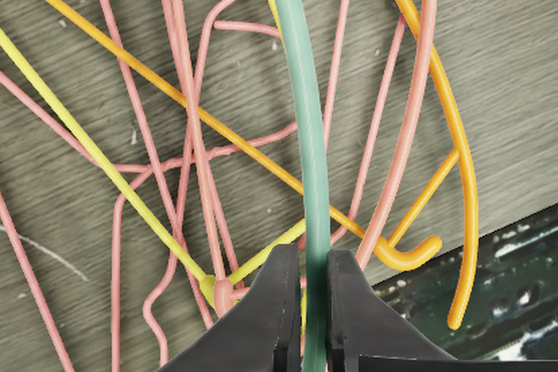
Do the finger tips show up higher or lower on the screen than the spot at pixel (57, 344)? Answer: higher
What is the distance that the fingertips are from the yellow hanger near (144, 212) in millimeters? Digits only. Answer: 139
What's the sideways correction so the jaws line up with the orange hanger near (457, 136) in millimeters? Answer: right: 66
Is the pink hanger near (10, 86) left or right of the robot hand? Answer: left
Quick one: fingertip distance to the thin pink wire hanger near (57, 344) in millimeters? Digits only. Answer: 186
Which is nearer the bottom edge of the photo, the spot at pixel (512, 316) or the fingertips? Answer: the spot at pixel (512, 316)
